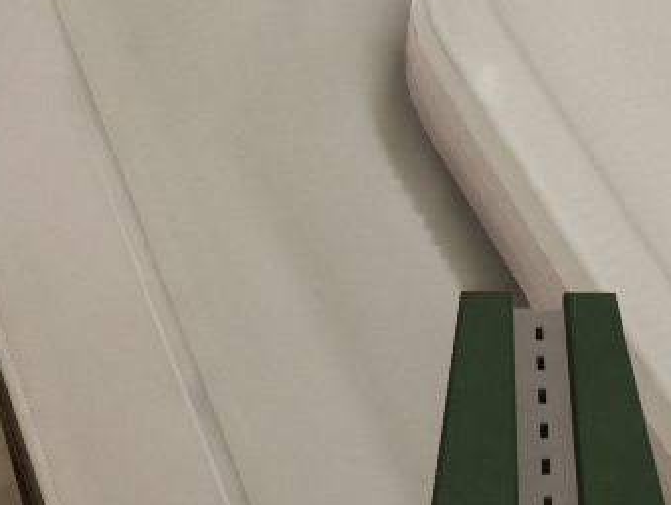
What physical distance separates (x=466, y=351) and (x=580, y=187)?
0.231 ft

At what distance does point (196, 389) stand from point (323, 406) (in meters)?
0.02

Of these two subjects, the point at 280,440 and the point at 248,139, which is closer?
the point at 280,440

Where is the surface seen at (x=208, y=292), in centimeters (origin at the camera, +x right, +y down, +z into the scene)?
(-1.7, 0.5, 21.5)

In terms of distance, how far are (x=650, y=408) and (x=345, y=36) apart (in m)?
0.08

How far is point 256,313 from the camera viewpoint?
21.4 cm

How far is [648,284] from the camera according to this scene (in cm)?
19.2

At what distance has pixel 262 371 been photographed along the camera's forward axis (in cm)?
21.0

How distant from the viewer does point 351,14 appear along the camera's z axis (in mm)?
237

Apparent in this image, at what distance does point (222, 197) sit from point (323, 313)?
23 millimetres

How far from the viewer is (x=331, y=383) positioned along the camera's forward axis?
210 mm

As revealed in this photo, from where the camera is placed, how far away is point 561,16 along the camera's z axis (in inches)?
8.36

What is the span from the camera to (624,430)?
0.12 meters

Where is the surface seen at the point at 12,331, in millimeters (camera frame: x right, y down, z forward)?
(-43, 10, 211)

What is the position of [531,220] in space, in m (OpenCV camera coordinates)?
(0.026, -0.004, 0.201)

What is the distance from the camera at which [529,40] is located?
0.21 metres

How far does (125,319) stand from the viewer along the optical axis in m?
0.21

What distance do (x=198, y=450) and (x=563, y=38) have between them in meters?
0.07

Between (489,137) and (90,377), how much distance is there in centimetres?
6.1
